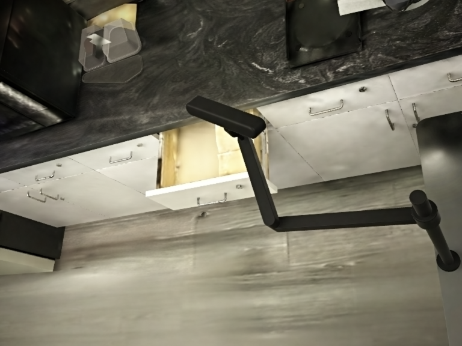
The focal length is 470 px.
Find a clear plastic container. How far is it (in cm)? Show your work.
Position in the image: (92, 51)
Edge pixels: (79, 52), (137, 31)
Span in pixels = √((137 − 79)² + (52 − 31)²) = 62 px
Physical span ≈ 24.2 cm
Depth = focal length × physical span / span in pixels = 470 × 24.2 / 62 = 183.5 cm
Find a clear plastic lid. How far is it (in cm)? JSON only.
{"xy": [112, 72], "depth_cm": 176.2}
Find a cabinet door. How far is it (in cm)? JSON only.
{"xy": [328, 146], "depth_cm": 172.3}
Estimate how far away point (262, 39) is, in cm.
147.7
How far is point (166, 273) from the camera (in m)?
2.393
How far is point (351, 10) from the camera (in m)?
1.071
